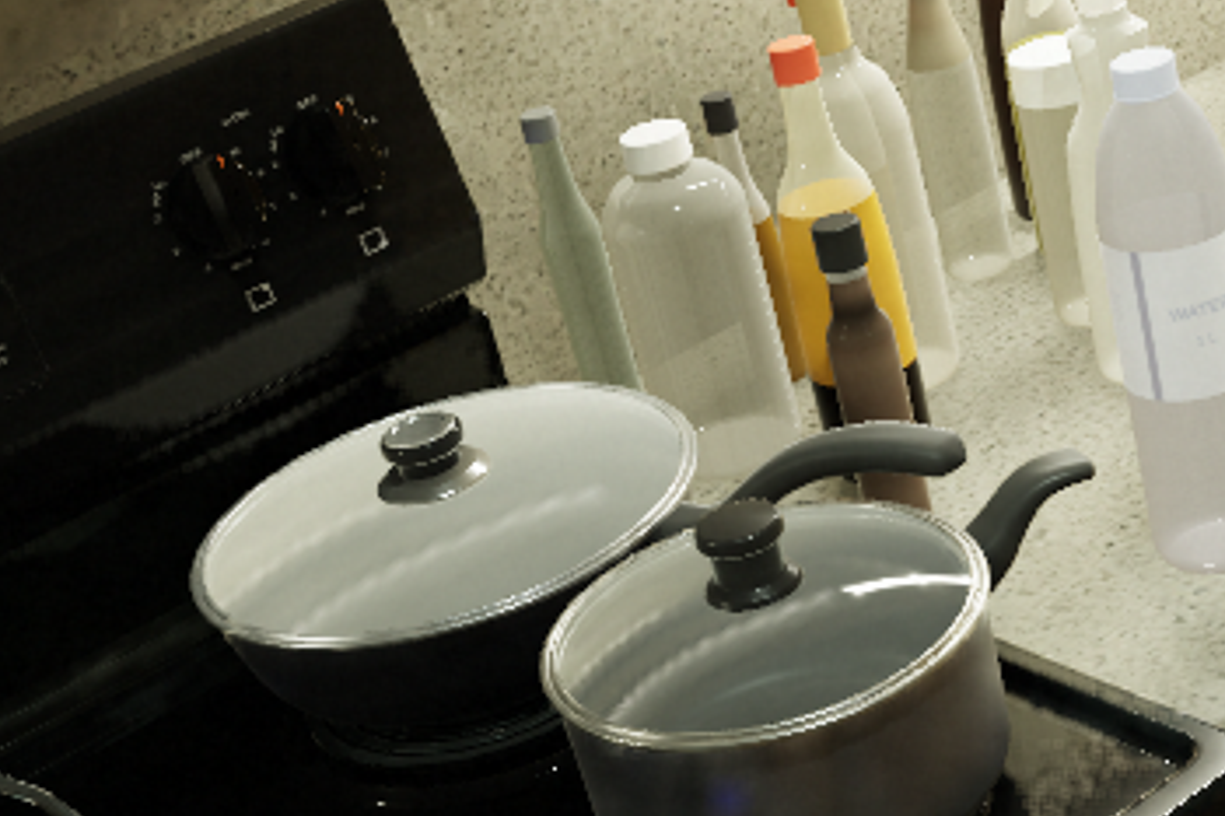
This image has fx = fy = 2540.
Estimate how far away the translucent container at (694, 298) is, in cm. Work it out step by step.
Real span ≈ 8.5 cm
Edge pixels: (627, 315), (766, 281)
Apparent span = sqrt((766 - 627)^2 + (315 - 281)^2) = 143 px
Distance from the camera = focal length * real span / apparent span = 2540 * 8.5 / 143 = 151.0 cm
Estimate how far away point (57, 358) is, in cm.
130.3
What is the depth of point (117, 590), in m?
1.369
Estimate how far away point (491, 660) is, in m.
1.190
